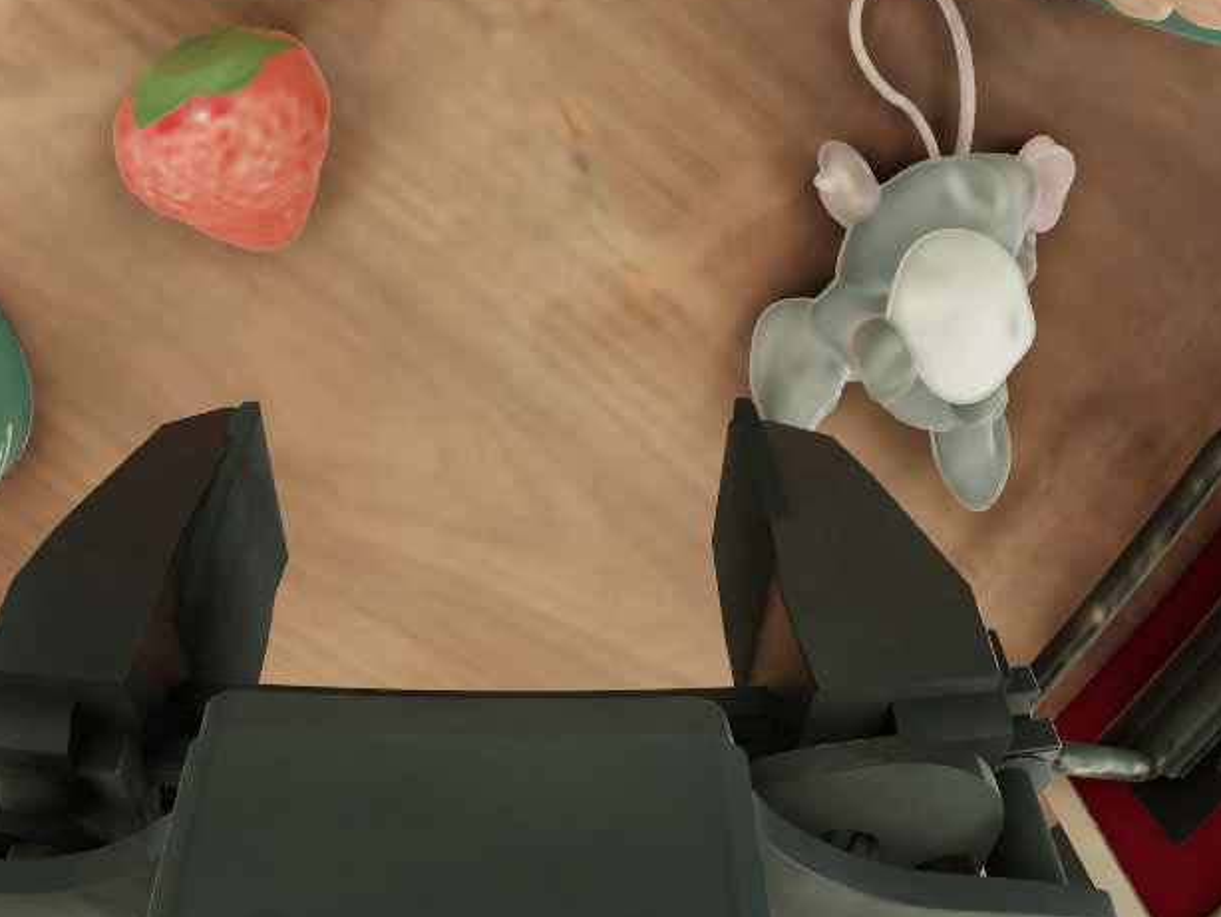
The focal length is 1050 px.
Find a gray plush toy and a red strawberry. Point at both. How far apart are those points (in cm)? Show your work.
Gray plush toy: pixel (919, 257), depth ≈ 18.3 cm
Red strawberry: pixel (223, 120), depth ≈ 16.6 cm
Gap across the image ≈ 12.3 cm
Depth gap = 18.3 - 16.6 = 1.7 cm
Distance = √(gap across the image² + depth gap²) = √(12.3² + 1.7²) = 12.4 cm
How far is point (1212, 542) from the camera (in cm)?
24.4
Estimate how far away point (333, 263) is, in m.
0.22
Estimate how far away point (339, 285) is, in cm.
21.8
